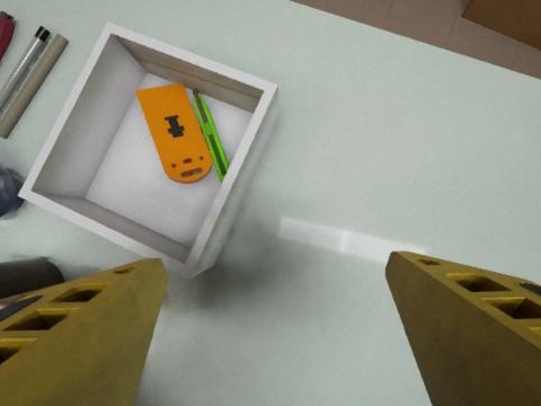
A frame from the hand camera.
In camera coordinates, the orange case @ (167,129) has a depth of 217 millimetres.
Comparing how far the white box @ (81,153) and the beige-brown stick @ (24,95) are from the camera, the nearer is the white box.
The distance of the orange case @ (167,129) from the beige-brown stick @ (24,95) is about 183 millimetres.
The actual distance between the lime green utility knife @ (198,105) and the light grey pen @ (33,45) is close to 213 millimetres.
